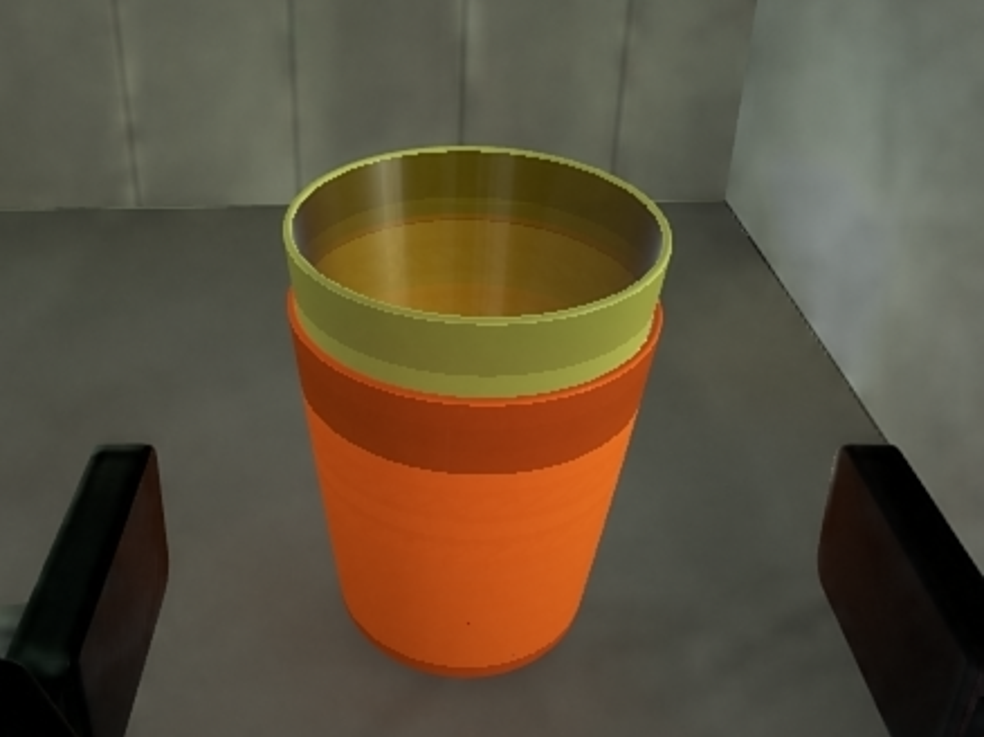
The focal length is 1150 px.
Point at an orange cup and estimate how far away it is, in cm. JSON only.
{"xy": [421, 499], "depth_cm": 22.1}
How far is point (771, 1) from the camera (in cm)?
42.1
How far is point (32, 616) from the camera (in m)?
0.115
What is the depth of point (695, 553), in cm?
29.4
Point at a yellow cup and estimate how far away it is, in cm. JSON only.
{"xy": [585, 248], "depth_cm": 25.7}
